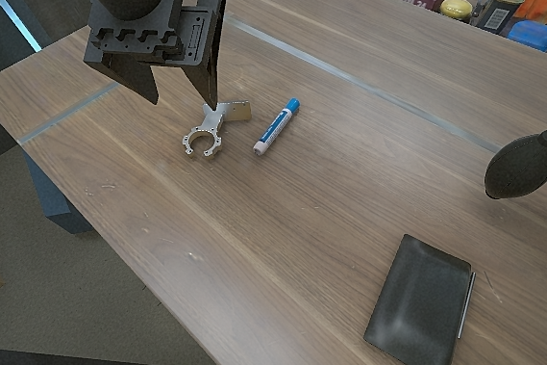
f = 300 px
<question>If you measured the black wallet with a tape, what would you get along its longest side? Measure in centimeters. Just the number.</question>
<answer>13.5</answer>
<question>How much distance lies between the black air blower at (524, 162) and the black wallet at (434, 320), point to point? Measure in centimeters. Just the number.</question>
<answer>17.8</answer>
